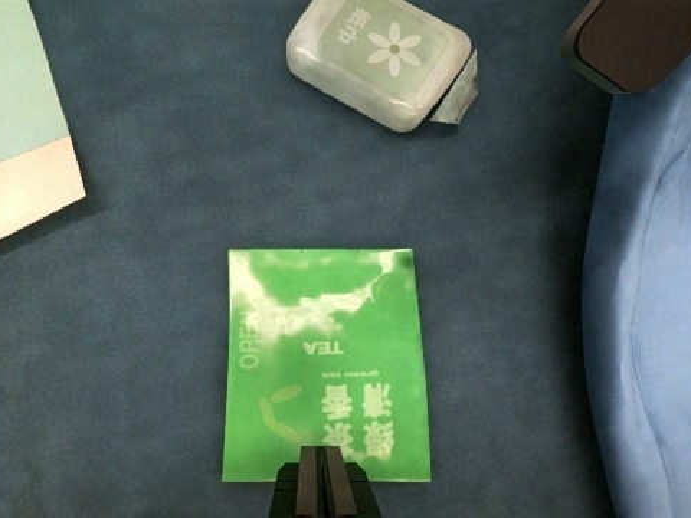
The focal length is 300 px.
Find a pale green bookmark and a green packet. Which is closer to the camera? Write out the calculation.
Pale green bookmark: pixel (3, 95), depth ≈ 15.4 cm
Green packet: pixel (331, 321), depth ≈ 13.0 cm
Compare the depths: 13.0 < 15.4
Answer: green packet
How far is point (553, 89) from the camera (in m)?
0.16
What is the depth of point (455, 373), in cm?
13.6
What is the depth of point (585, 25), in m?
0.06
